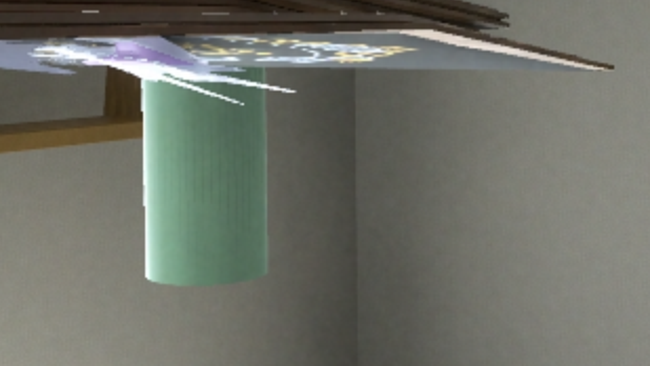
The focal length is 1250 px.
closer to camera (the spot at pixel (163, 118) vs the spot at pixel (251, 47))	the spot at pixel (251, 47)
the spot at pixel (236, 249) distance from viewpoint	1.48 m
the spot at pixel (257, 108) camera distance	1.48 m
